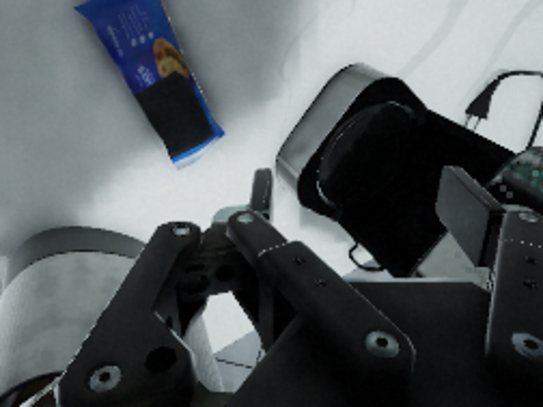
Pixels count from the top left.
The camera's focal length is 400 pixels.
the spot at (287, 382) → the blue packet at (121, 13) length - 24 centimetres
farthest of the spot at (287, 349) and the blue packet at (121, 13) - the blue packet at (121, 13)
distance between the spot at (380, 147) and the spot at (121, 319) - 33 centimetres
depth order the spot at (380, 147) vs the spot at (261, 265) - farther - the spot at (380, 147)
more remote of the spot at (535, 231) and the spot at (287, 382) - the spot at (535, 231)
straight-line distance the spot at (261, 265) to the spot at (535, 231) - 8 centimetres
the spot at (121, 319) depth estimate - 9 centimetres
